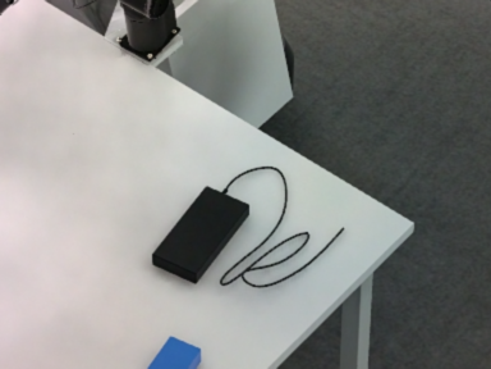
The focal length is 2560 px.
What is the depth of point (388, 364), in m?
5.279
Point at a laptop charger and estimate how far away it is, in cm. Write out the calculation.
Location: (198, 245)
Endpoints: (180, 218), (222, 251)
Apparent span = √((222 − 180)² + (251 − 218)²) = 53 px
Actual span ≈ 9.5 cm
Depth = focal length × actual span ÷ apparent span = 2560 × 9.5 ÷ 53 = 458.9 cm
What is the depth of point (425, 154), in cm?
567.0
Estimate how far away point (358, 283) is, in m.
4.471
